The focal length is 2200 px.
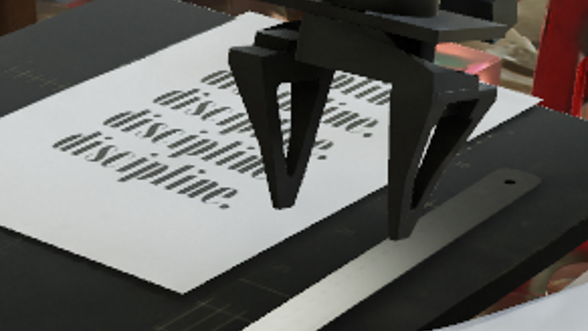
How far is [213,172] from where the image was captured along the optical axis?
1122mm

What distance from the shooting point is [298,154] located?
3.329ft

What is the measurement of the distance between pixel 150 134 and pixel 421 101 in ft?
0.866

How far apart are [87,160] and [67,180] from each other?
0.026 m

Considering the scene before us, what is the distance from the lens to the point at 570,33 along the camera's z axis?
9.083ft

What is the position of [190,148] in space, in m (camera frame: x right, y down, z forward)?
(-0.054, -0.009, 1.149)

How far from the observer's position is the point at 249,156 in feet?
3.741

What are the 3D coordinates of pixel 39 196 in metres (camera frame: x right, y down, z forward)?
(-0.126, 0.016, 1.096)

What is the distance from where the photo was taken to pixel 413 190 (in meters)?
0.987

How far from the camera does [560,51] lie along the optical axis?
109.49 inches

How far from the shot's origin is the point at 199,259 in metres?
1.032

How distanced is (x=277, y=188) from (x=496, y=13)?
0.136m

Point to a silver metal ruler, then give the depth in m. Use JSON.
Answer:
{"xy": [378, 265], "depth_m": 1.027}

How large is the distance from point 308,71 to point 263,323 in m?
0.120

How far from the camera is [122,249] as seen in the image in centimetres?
104.2
